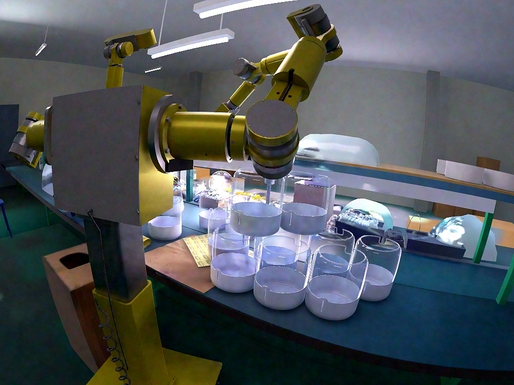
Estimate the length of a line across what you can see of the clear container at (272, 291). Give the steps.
Actual span ≈ 16.7 cm
Edges: (255, 269), (308, 276)
Span in the image = √((308 - 255)² + (276 - 269)²) = 53 px
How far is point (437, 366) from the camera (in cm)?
45.6
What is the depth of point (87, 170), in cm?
49.4
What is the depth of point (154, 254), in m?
1.027
